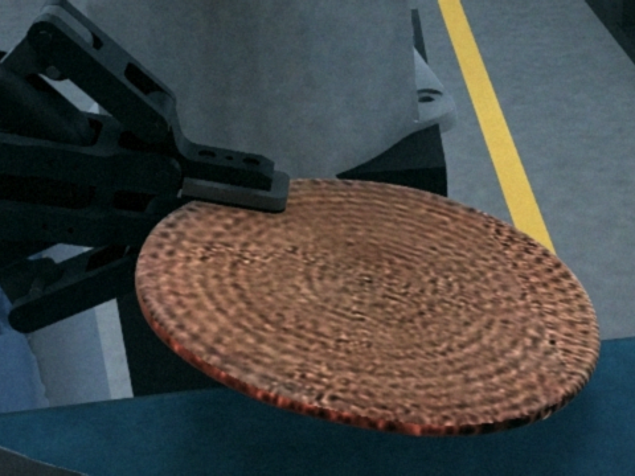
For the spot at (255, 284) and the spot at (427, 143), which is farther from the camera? the spot at (427, 143)
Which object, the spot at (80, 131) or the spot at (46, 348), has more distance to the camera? the spot at (46, 348)
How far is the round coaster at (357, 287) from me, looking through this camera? around 48 cm
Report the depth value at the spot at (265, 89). around 63 cm
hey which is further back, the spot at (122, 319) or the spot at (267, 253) the spot at (122, 319)
